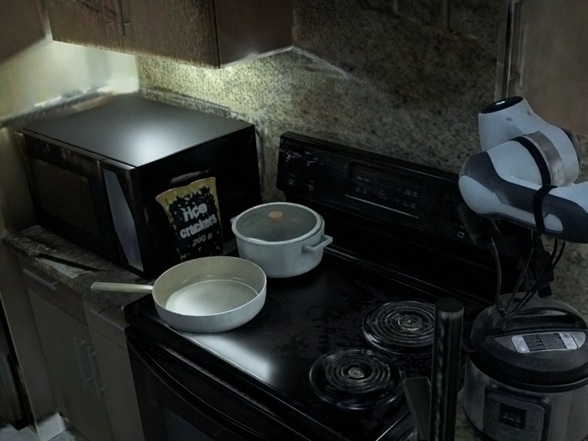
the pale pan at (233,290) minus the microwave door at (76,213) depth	-0.33 m
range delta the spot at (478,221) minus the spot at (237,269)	-0.68 m
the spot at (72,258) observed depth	2.15 m
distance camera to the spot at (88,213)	2.06 m
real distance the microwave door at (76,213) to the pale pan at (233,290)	0.63 m
